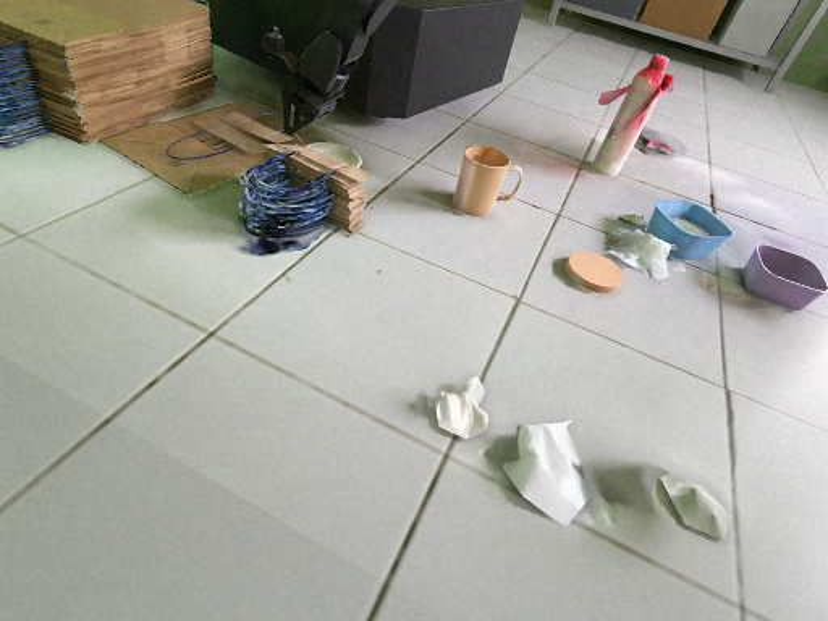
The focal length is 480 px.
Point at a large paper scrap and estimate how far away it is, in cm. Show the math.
Pixel: (539, 476)
Edge pixels: (512, 482), (582, 466)
Apparent size = √((582 - 512)² + (482 - 466)²) = 72 px
True size ≈ 7.8 cm
Distance = focal length × true size / apparent size = 480 × 7.8 / 72 = 52.0 cm
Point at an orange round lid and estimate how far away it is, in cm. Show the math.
Pixel: (607, 275)
Edge pixels: (569, 260), (620, 285)
Apparent size = √((620 - 569)² + (285 - 260)²) = 57 px
True size ≈ 9.0 cm
Distance = focal length × true size / apparent size = 480 × 9.0 / 57 = 75.8 cm
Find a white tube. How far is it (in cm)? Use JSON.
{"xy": [642, 99], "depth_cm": 101.0}
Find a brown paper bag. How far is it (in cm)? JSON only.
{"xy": [207, 168], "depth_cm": 82.9}
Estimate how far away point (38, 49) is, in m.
0.74
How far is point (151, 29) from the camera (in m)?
0.84
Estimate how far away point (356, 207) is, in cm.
76.4
